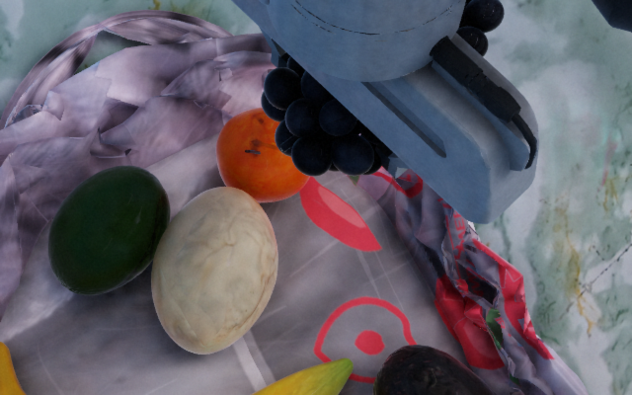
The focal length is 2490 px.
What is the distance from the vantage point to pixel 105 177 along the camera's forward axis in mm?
1304

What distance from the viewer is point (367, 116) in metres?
1.131

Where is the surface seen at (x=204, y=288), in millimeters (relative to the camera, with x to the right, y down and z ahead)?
(-57, 47, 1275)

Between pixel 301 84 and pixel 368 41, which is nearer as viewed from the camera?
pixel 368 41

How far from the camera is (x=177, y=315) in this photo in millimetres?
1280

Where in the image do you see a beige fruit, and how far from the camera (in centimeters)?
(194, 293), 127.5 centimeters

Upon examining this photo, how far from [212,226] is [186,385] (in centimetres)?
8.9

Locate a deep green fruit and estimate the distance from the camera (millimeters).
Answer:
(86, 250), 1285 millimeters

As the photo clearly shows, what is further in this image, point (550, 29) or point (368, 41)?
point (550, 29)

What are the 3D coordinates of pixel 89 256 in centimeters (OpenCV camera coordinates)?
(-11.7, 3.0, 128.5)

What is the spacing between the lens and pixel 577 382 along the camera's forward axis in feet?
4.211

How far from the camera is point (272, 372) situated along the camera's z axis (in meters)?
1.317

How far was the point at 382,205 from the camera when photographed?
136.0 cm

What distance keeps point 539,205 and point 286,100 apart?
246 mm

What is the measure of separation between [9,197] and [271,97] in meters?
0.201

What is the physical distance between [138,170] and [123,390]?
0.380 feet

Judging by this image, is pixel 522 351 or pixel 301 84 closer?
pixel 301 84

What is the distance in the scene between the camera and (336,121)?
3.800ft

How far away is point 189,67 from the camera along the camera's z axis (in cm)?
134.8
